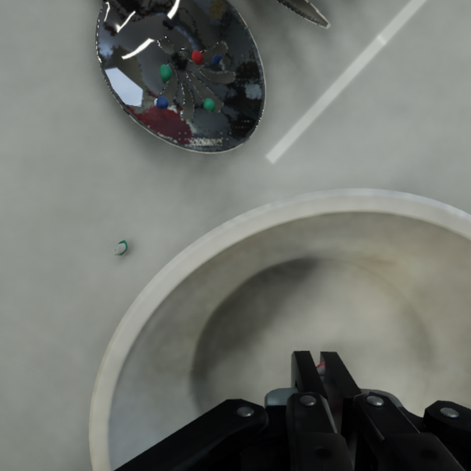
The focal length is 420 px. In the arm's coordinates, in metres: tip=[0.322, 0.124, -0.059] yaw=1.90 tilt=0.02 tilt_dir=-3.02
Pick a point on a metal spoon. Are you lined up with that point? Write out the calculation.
Metal spoon: pixel (125, 54)
Spot straight below the gripper: (305, 357)
Error right in the picture ~ -0.071 m
Error up in the picture ~ 0.118 m
Picture right, in the arm's axes = (cos(yaw), sin(yaw)) = (cos(1.90), sin(1.90)) = (-0.323, 0.946)
Picture up, in the arm's axes = (-sin(yaw), cos(yaw)) = (-0.946, -0.323)
Move = error right * picture right + error up * picture up = -0.071 * (-0.323, 0.946) + 0.118 * (-0.946, -0.323) = (-0.089, -0.105) m
Goal = tip + move = (0.322, 0.124) + (-0.089, -0.105) = (0.233, 0.019) m
Length of the move = sqrt((-0.089)**2 + (-0.105)**2) = 0.138 m
Lined up (within 0.02 m)? 0.138 >= 0.02, so no
